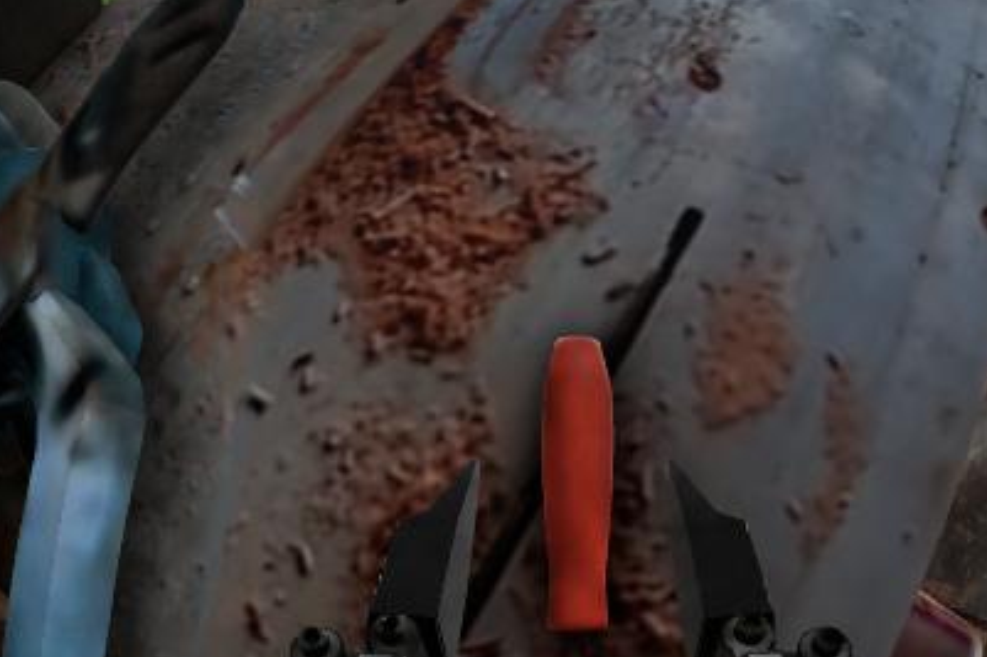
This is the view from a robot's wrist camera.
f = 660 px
(1) distance from camera to pixel (57,227)? Answer in a sentence.
Solution: I'd say 18.3 cm.
(2) Fingertips to pixel (119,377): how far? Tell me briefly.
Solution: Roughly 13.8 cm.
(3) For the gripper to line up with pixel (57,227), what vertical move in the end effector's frame is needed? Answer in a sentence.
Solution: Moving 5.5 cm up aligns it.
